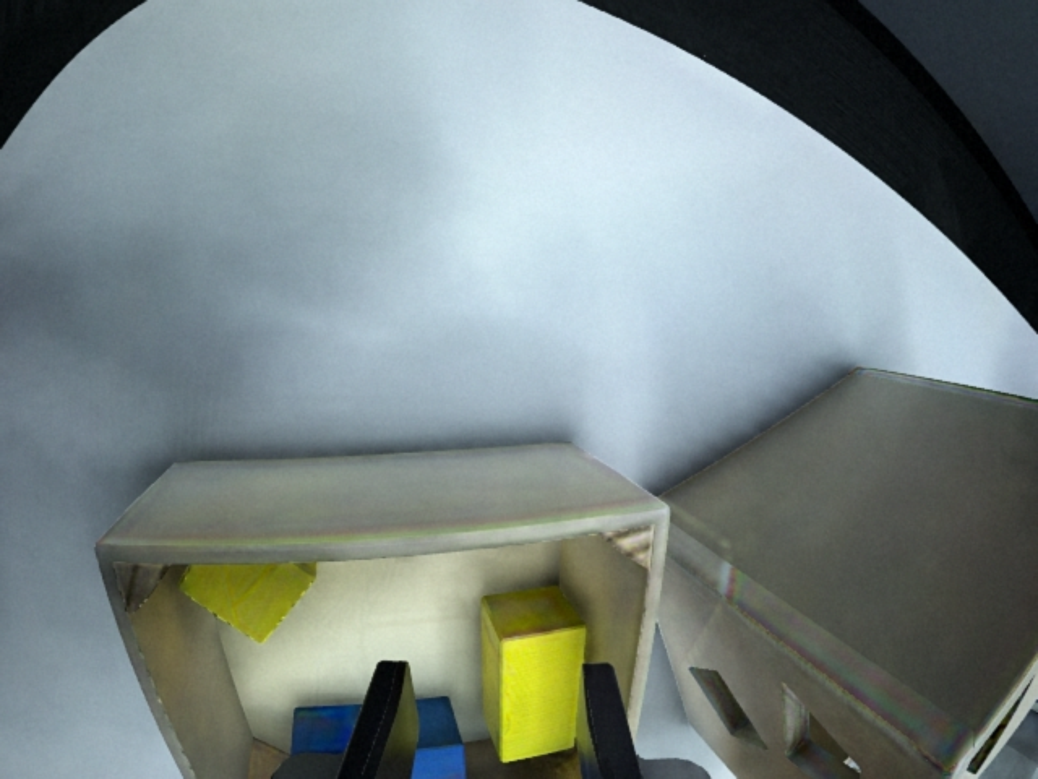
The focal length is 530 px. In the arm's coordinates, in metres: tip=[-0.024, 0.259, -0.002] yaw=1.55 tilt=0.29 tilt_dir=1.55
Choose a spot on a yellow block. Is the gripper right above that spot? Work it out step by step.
Yellow block: pixel (547, 648)
Going straight down, the gripper lands at: (443, 552)
Offset right in the image ~ 0.027 m
Offset up in the image ~ -0.024 m
Image right, in the arm's axes = (cos(yaw), sin(yaw)) = (cos(1.55), sin(1.55)) = (0.021, 1.000)
Image up, in the arm's axes = (-sin(yaw), cos(yaw)) = (-1.000, 0.021)
Move = offset right * image right + offset up * image up = 0.027 * (0.021, 1.000) + (-0.024) * (-1.000, 0.021) = (0.025, 0.026) m
New position = tip + move = (-0.024, 0.259) + (0.025, 0.026) = (0.001, 0.285) m
Distance to move = sqrt(0.025**2 + 0.026**2) = 0.036 m
Lined up (within 0.02 m)? 0.036 >= 0.02, so no
